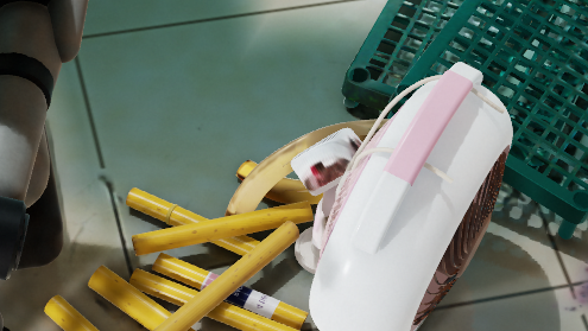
In the comparison between the green grid shelf near x=372, y=91 and point x=360, y=274, the closer to the camera is point x=360, y=274.
The depth of point x=51, y=197 is 1.9 m.
The yellow pole near x=174, y=211 sits 2.0 m from the camera.
In camera coordinates, the yellow tube near x=196, y=311 has a depth of 1.9 m.
From the green grid shelf near x=372, y=91 to point x=51, y=197 it is 0.4 m.
